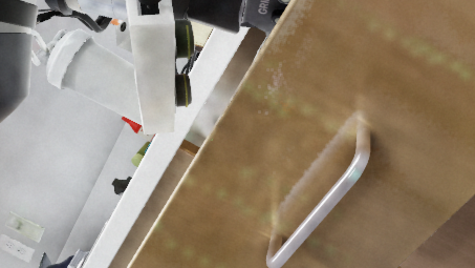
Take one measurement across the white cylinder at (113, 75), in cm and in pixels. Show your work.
True size ≈ 8.0 cm
Edges: (101, 104), (122, 58)
Size in the image = √((122 - 101)² + (104 - 58)²) = 51 px
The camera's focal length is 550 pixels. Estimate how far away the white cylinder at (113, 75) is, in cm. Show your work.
Distance = focal length × true size / size in the image = 550 × 8.0 / 51 = 86.3 cm
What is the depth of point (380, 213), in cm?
34.6
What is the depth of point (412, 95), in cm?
30.0
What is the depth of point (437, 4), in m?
0.27
